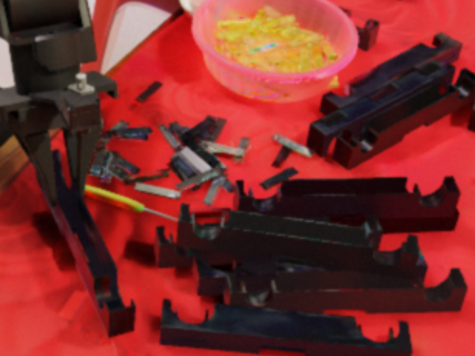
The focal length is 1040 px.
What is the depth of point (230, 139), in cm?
102.1
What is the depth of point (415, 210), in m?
0.90
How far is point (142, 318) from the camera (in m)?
0.84
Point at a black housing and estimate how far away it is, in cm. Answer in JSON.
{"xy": [96, 267], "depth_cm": 85.6}
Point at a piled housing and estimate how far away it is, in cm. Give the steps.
Position in the image: (392, 295)
Edge pixels: (223, 294), (467, 290)
Apparent size = √((467 − 223)² + (294 − 290)²) = 244 px
Physical size ≈ 19.7 cm
Depth = focal length × physical size ÷ apparent size = 1040 × 19.7 ÷ 244 = 84.0 cm
